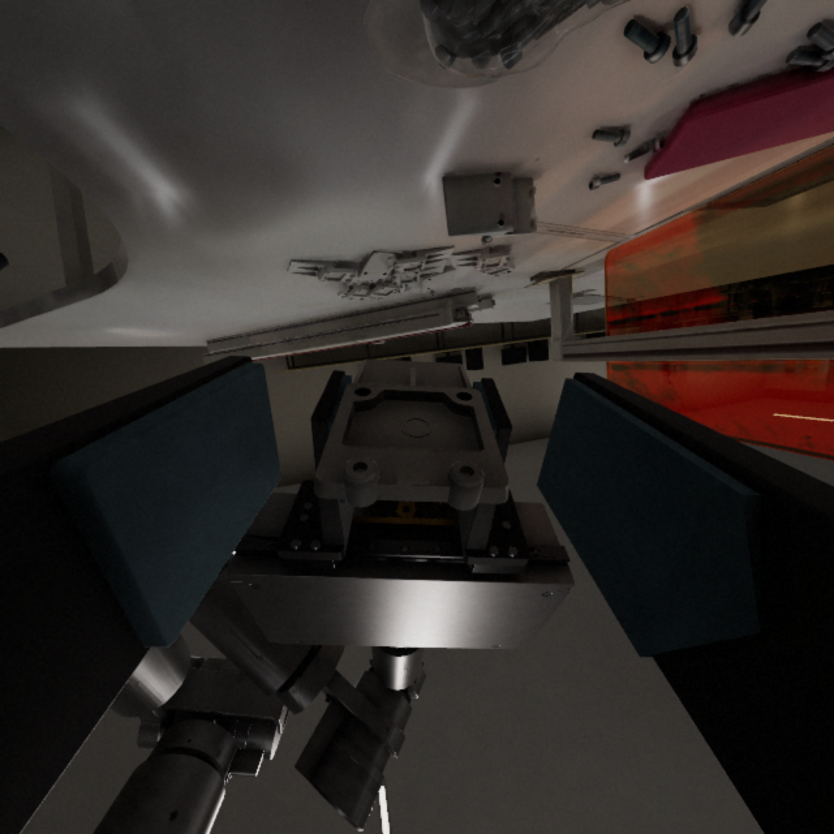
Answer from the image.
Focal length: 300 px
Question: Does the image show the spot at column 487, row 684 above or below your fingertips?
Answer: below

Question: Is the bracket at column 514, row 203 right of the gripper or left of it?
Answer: right

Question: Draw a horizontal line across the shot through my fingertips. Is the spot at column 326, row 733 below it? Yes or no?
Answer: yes

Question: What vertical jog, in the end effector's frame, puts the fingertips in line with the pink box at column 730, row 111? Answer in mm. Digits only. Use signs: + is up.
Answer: +130

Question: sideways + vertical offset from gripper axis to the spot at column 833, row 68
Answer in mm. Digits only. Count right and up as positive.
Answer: (+249, +143)

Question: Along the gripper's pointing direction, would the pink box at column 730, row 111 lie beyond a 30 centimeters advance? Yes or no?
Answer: no

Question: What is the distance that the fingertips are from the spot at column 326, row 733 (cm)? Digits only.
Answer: 28.9

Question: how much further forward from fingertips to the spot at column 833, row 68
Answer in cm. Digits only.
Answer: 18.3

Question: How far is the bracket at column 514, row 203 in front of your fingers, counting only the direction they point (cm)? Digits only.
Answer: 25.9

